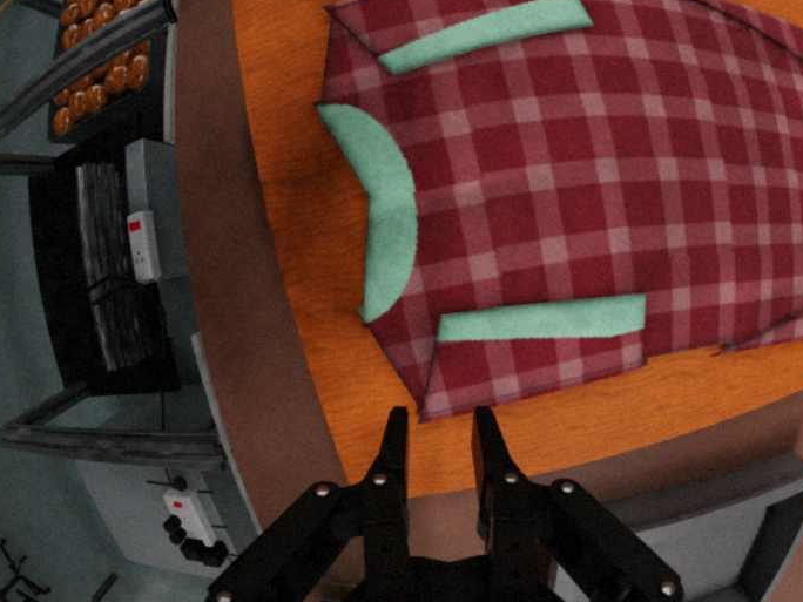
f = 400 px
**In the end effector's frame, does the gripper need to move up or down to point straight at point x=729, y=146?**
In the tool frame, the vertical direction toward point x=729, y=146 is up.

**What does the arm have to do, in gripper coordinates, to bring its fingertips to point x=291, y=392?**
The TCP reaches point x=291, y=392 after a tool-frame translation of 13 centimeters left, 8 centimeters down and 15 centimeters forward.

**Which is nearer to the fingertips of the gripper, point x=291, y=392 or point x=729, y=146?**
Point x=291, y=392 is the nearer one.

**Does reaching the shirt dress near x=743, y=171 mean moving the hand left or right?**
Should be right.

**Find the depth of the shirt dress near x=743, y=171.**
The camera is 18 centimeters from the shirt dress near x=743, y=171.

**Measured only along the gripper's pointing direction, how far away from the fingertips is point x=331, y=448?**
It's 14 centimeters.

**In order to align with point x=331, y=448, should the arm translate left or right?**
Point x=331, y=448? left.

